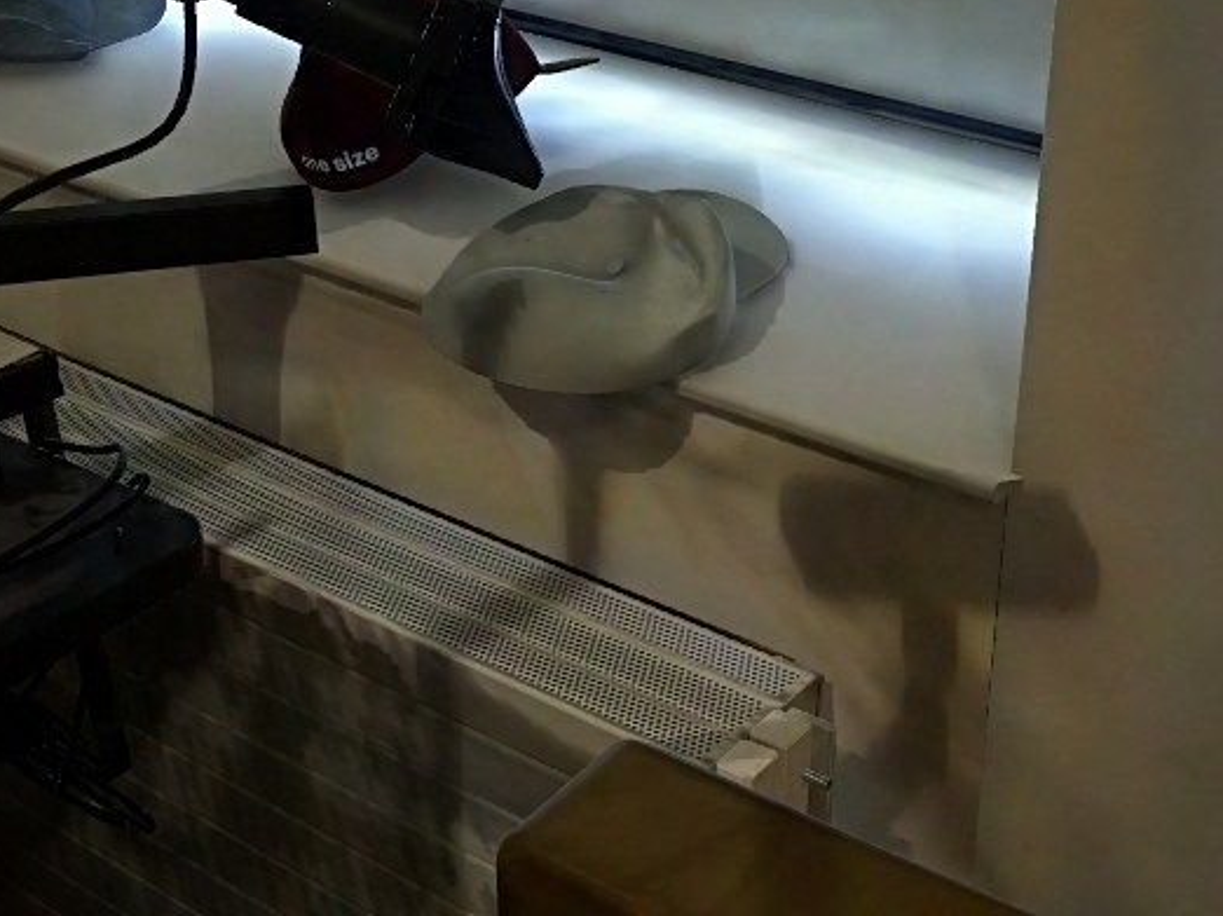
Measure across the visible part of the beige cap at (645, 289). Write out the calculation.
Real size ≈ 20.9 cm
Opposite edges: (431, 289), (761, 289)
Size in pixels = 761 - 431 = 330 px
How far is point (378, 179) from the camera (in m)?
1.386
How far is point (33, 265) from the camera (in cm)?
72.6
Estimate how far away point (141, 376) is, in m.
1.508
